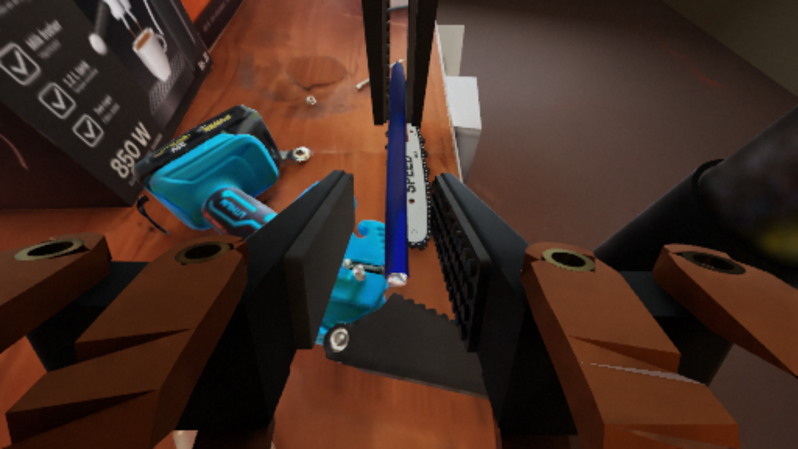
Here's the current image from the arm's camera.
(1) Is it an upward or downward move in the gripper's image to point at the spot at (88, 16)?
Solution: Up.
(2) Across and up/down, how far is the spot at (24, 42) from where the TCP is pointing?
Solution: Left by 0.269m, up by 0.074m.
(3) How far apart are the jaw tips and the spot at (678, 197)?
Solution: About 0.419m.
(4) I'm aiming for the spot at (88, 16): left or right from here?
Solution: Left.
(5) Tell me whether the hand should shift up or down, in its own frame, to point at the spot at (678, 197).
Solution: Down.
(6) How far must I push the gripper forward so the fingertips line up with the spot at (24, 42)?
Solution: About 0.147m.
